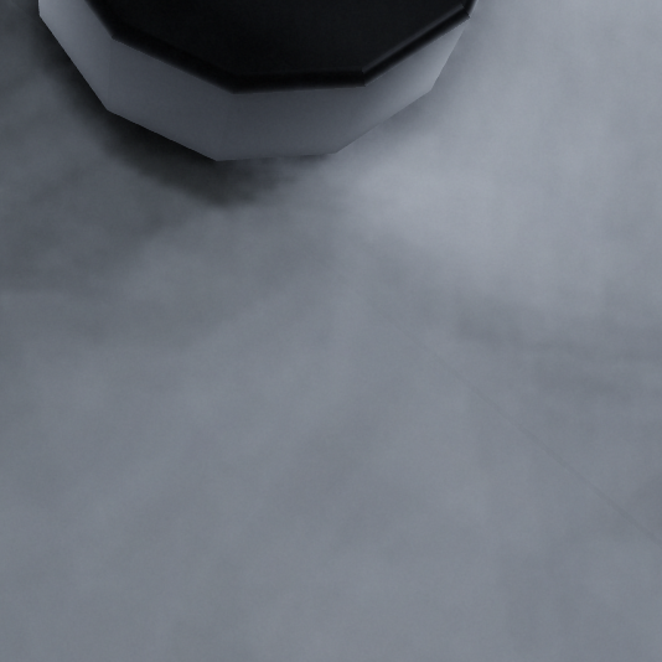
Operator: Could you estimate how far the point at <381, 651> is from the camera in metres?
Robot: 0.237 meters.
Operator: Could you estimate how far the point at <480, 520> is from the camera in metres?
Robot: 0.242 meters.
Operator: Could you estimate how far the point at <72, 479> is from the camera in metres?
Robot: 0.236 meters.
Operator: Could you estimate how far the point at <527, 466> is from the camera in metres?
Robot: 0.244 meters.
